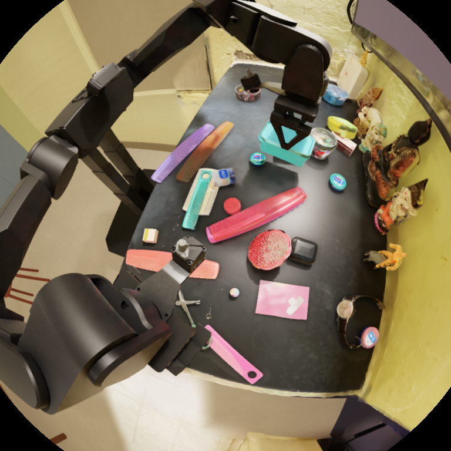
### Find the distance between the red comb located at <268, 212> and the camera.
About 37.4 cm

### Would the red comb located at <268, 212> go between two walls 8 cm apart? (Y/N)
Y

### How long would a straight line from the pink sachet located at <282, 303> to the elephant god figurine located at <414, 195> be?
About 32.5 cm

